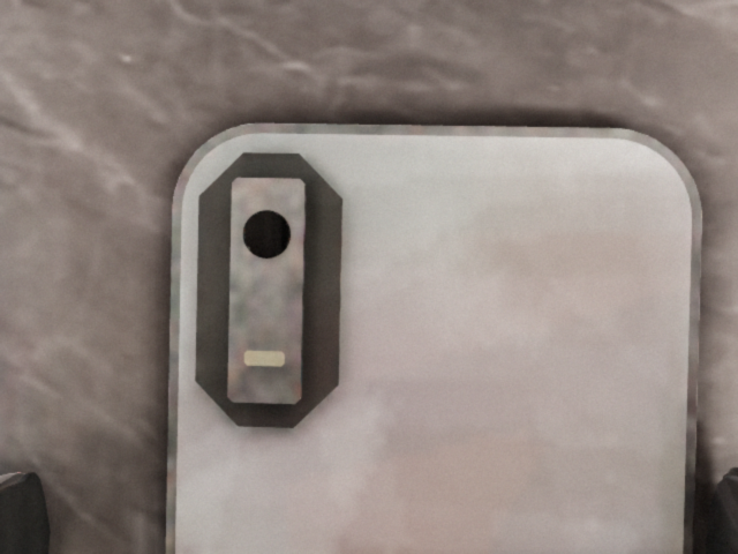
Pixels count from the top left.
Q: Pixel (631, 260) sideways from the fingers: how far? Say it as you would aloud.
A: three centimetres to the right
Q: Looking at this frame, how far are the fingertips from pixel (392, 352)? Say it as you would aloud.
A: two centimetres
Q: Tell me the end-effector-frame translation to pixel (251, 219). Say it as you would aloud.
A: two centimetres to the left, four centimetres up, one centimetre forward
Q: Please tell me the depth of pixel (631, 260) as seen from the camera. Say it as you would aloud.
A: ten centimetres
